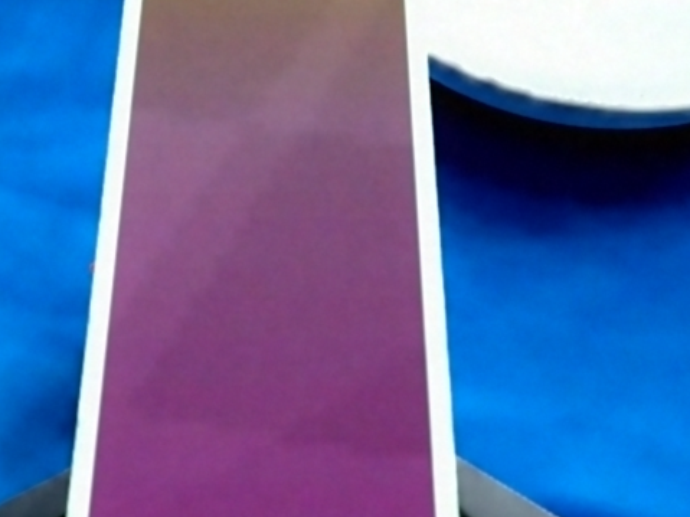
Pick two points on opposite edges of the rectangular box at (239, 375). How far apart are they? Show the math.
Real size ≈ 3.7 cm
Edge pixels: (82, 375), (447, 375)
Size in the image = 447 - 82 = 365 px
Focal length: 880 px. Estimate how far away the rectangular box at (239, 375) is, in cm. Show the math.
Depth = focal length · real size / size in the image = 880 · 3.7 / 365 = 8.9 cm
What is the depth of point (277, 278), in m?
0.094
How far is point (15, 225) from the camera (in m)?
0.268
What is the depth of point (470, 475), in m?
0.104
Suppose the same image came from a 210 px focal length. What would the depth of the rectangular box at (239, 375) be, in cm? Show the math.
Depth = focal length · real size / size in the image = 210 · 3.7 / 365 = 2.1 cm
